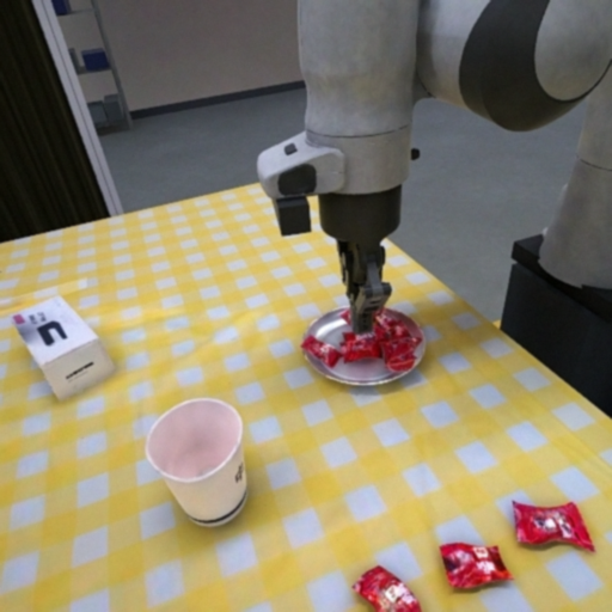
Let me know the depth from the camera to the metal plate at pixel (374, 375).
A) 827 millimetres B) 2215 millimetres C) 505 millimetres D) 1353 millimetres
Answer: C)
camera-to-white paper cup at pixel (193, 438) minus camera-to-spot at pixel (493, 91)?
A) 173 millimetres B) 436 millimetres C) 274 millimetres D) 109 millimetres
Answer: D)
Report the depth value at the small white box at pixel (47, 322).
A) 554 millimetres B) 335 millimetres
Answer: A)
